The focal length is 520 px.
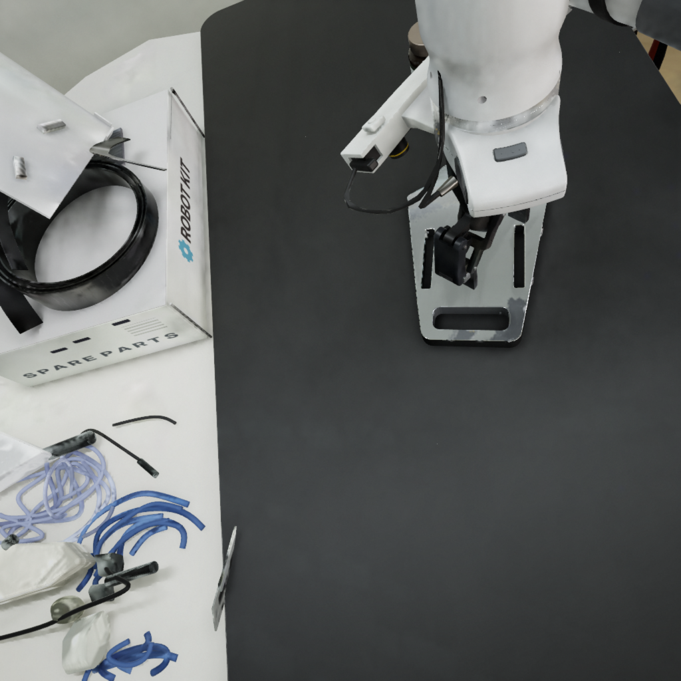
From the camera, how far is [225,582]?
23.46 inches

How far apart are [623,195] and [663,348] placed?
0.21 metres

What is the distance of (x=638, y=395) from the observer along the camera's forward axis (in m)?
0.56

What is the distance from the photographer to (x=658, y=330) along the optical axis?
580 millimetres

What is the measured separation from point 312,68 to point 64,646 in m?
0.94

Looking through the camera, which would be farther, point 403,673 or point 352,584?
point 352,584

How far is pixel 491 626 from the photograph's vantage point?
51.3 cm

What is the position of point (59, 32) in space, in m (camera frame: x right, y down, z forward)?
(-0.938, -1.027, 1.746)

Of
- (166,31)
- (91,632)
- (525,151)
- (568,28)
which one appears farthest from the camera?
(166,31)

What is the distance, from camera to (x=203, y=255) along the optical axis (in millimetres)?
837

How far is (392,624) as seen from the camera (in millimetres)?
538

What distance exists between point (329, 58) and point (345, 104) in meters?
0.12

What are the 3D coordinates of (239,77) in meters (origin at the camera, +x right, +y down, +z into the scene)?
(-0.188, -0.487, 0.969)

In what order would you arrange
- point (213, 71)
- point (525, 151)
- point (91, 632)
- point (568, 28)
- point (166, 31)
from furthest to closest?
point (166, 31) > point (213, 71) > point (568, 28) > point (91, 632) > point (525, 151)

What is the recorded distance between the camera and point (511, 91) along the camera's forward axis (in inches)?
12.72

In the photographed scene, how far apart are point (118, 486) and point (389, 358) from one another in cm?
41.2

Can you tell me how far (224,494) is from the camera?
0.65 metres

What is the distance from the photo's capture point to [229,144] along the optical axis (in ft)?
2.96

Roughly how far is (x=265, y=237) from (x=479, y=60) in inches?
20.88

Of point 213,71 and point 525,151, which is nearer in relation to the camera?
point 525,151

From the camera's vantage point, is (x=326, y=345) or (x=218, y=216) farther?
(x=218, y=216)

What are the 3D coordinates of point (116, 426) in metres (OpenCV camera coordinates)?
(-0.326, 0.125, 0.760)

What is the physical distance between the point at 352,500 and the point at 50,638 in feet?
1.41
